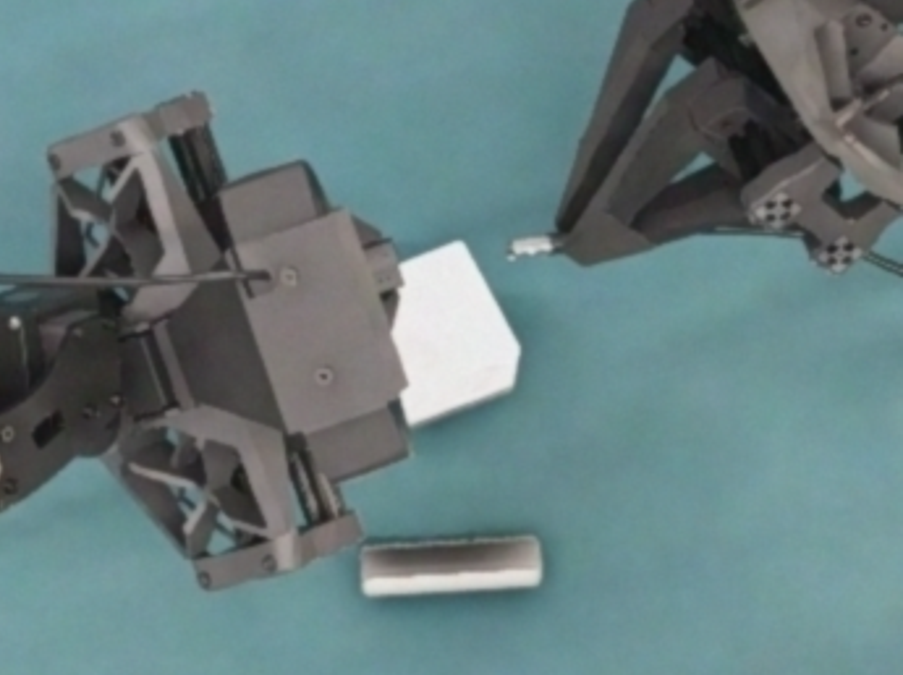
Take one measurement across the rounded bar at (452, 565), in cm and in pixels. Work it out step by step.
Physical size ≈ 5.9 cm
Opposite edges: (361, 571), (538, 560)
Size in the image = √((538 − 361)² + (571 − 560)²) = 177 px
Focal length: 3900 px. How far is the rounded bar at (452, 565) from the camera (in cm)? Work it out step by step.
Depth = focal length × physical size ÷ size in the image = 3900 × 5.9 ÷ 177 = 130.0 cm
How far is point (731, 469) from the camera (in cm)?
132.5
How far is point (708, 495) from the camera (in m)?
1.320
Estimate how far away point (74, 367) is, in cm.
113.5
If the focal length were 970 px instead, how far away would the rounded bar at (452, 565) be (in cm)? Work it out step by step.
Depth = focal length × physical size ÷ size in the image = 970 × 5.9 ÷ 177 = 32.3 cm
